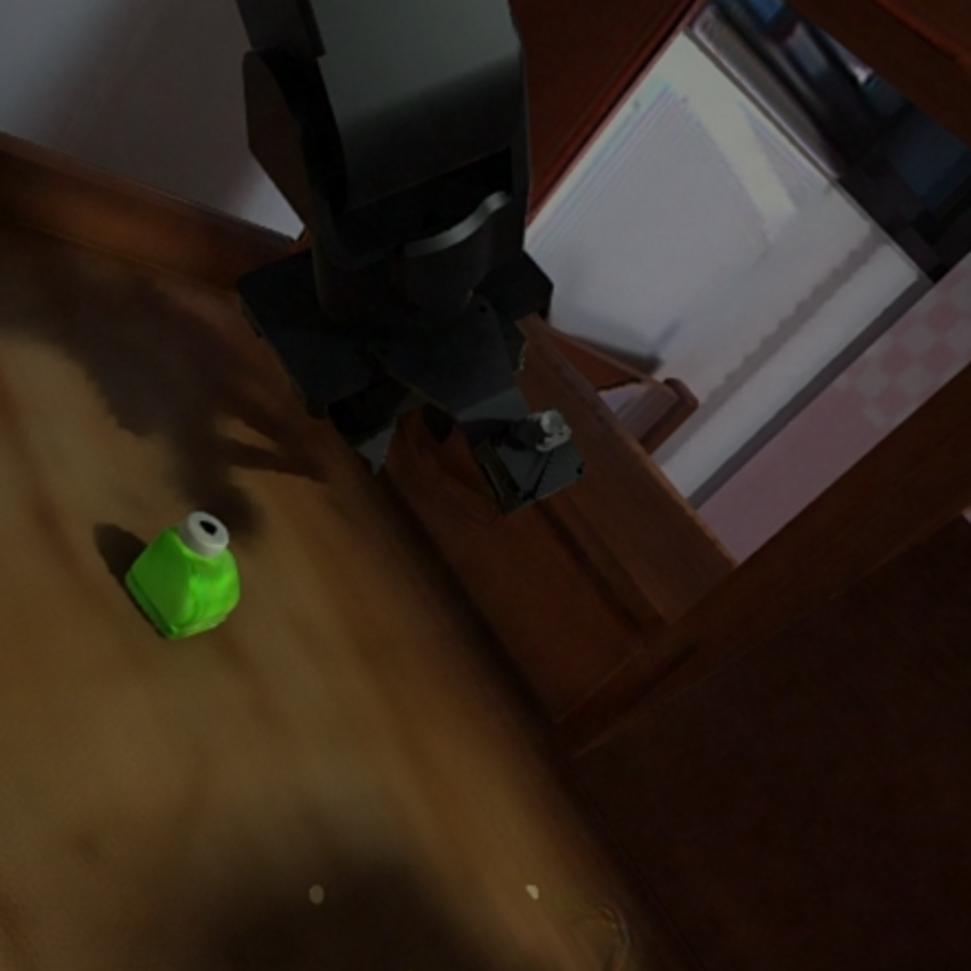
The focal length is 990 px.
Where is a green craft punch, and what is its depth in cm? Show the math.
Location: (194, 548)
Edge pixels: (160, 533), (219, 621)
Apparent span = sqrt((219 - 160)^2 + (621 - 533)^2) = 106 px
Physical span ≈ 3.6 cm
Depth = focal length * physical span / apparent span = 990 * 3.6 / 106 = 33.6 cm
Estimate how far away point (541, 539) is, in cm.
43.9
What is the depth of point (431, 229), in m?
0.306
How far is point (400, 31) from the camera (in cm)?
26.0
